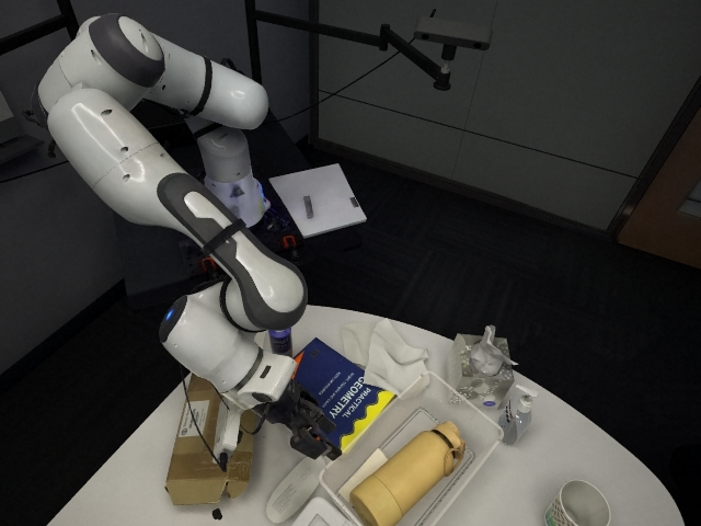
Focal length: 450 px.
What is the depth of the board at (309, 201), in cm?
139.0
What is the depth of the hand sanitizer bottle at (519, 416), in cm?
97.8
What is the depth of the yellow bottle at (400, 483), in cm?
85.4
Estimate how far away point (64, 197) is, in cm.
166.7
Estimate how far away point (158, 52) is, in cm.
63.7
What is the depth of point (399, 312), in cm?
214.3
